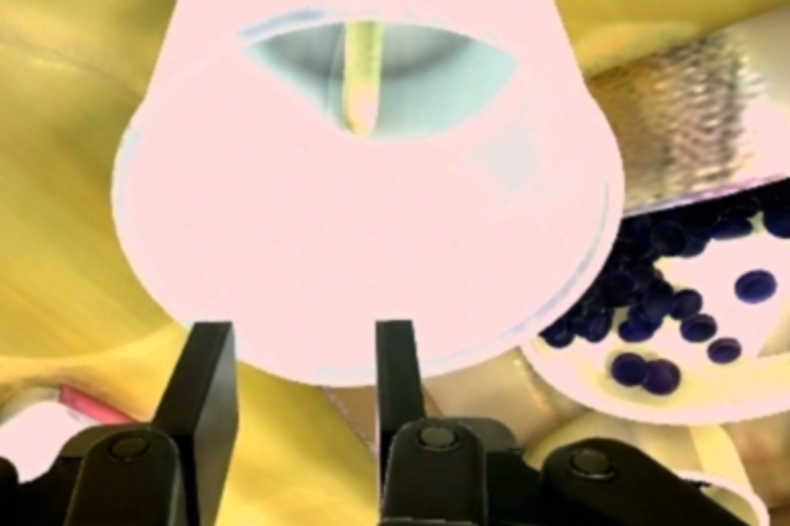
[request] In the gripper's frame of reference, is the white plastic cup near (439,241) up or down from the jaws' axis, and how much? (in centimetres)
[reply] Down: 1.6 centimetres
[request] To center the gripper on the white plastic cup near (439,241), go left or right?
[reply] Right
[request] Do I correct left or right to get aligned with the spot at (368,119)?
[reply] Right
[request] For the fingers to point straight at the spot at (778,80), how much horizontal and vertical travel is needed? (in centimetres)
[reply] Right: 14.8 centimetres / up: 2.4 centimetres
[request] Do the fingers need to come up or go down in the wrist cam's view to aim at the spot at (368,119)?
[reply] Up
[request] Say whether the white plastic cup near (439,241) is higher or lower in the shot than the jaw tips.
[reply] Higher
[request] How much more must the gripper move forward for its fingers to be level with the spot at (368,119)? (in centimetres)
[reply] 15.6 centimetres
